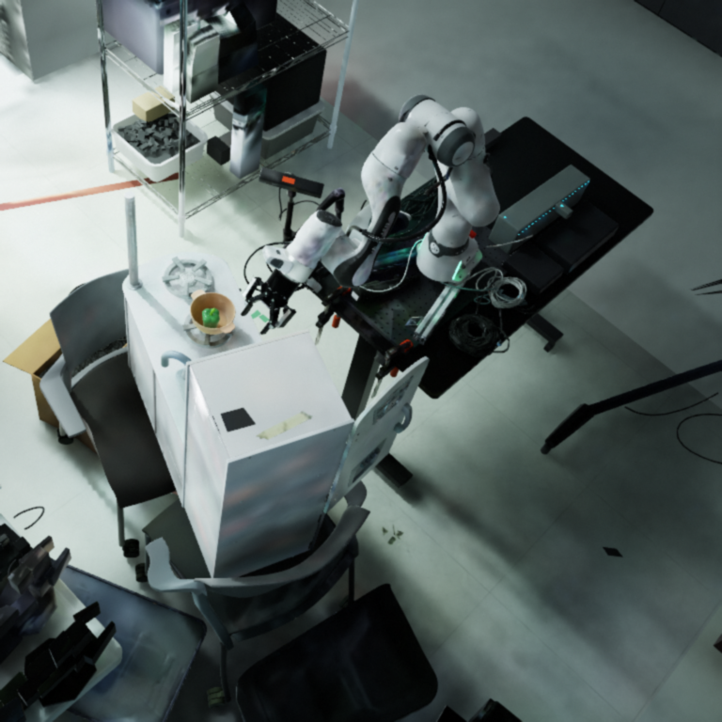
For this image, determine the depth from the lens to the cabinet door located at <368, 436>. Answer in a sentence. From the lens, the cabinet door located at <368, 436> is about 2.12 meters away.
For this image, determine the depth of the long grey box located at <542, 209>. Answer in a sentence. From the lens, the long grey box located at <542, 209> is about 2.99 meters away.
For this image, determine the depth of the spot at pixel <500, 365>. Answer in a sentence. From the lens, the spot at pixel <500, 365> is about 3.70 meters away.
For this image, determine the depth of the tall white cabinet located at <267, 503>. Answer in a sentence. From the lens, the tall white cabinet located at <267, 503> is about 2.14 meters away.
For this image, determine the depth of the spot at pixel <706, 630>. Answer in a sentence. From the lens, the spot at pixel <706, 630> is about 3.19 meters away.
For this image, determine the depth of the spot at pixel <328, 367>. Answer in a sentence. From the lens, the spot at pixel <328, 367> is about 3.56 meters away.
